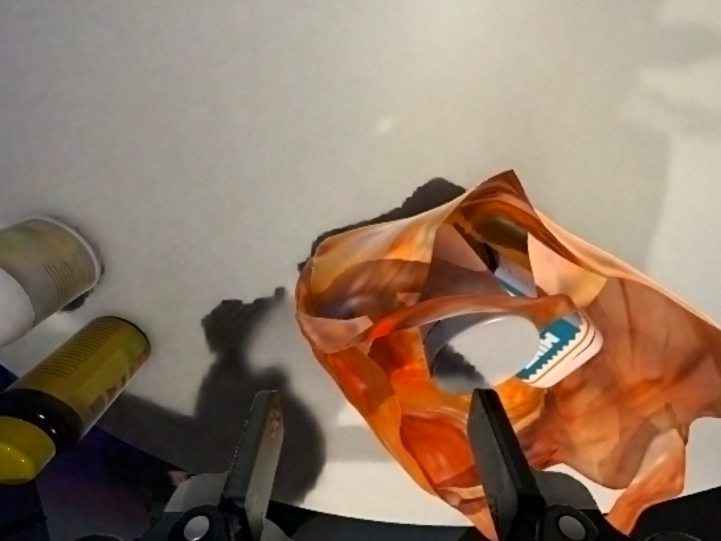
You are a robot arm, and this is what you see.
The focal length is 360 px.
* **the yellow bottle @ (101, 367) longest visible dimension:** 90 mm
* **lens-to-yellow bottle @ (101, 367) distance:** 242 mm
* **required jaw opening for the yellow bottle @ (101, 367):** 50 mm
